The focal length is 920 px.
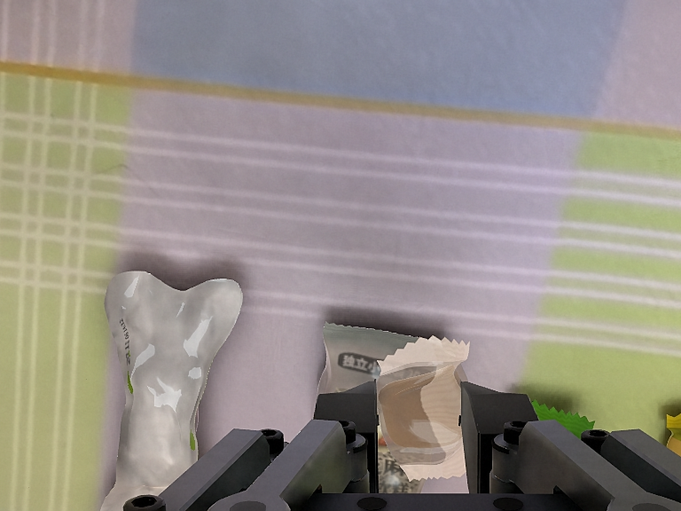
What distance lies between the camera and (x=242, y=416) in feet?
1.052

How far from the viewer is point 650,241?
0.958 feet

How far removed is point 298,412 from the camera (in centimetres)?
31.9

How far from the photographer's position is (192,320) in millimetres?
289

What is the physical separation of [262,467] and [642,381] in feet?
0.644

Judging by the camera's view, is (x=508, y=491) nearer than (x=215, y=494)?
No

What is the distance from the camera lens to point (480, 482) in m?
0.172

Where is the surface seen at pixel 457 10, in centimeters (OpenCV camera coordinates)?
(3.4, -7.2, 27.1)

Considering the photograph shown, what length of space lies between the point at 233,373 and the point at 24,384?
2.86 inches

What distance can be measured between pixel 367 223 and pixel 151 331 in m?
0.076

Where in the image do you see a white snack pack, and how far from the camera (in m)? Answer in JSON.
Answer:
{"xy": [176, 366], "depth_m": 0.292}

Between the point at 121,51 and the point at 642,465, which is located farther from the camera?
the point at 121,51

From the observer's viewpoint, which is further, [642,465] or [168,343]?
[168,343]

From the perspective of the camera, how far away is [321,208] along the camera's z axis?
0.954 ft

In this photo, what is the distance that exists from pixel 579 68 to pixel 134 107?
0.444 ft

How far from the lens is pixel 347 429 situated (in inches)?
6.37

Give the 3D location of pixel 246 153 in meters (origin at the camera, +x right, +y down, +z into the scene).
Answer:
(-0.029, -0.032, 0.286)

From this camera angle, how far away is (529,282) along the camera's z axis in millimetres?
298
